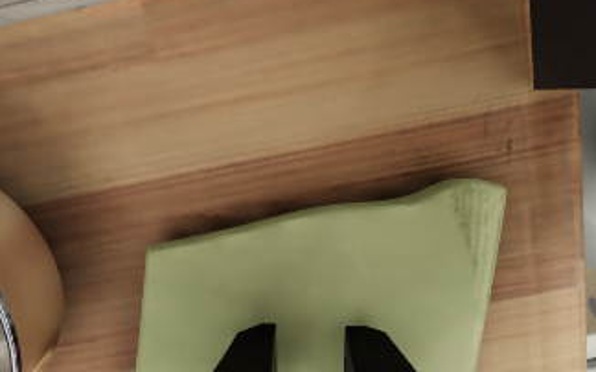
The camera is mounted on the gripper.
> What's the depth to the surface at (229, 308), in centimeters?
11.0 cm
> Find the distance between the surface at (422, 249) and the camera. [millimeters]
106 mm
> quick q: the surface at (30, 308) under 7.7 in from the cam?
yes
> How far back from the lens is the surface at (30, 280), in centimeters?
10.3 cm
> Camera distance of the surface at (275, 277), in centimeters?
10.8 cm
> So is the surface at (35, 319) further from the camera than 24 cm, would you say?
no
